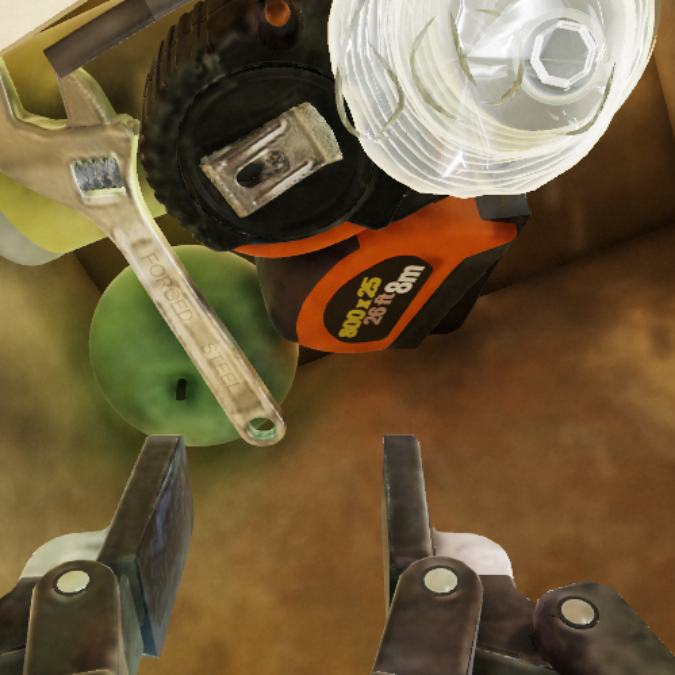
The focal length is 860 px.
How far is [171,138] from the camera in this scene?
0.702 ft

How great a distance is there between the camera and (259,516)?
0.949 ft

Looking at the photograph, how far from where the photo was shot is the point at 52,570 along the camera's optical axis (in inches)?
4.93

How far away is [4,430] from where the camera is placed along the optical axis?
261 millimetres

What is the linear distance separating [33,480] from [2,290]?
0.07 metres

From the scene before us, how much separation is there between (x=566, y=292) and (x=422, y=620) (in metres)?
0.23

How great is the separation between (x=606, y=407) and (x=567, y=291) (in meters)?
0.08

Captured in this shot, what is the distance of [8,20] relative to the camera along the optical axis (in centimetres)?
8.5

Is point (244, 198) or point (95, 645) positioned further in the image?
point (244, 198)

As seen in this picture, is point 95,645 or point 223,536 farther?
point 223,536

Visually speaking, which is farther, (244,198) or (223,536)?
(223,536)

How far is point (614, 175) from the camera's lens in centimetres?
32.2

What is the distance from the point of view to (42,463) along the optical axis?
273 millimetres

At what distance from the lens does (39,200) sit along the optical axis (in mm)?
263

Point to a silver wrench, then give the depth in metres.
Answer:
(92, 135), 0.241 metres

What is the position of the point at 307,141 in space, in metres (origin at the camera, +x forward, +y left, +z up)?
(0.217, 0.007, 0.049)

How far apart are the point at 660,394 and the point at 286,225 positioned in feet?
0.39

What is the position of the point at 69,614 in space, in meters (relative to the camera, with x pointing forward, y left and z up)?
(0.117, 0.037, -0.038)
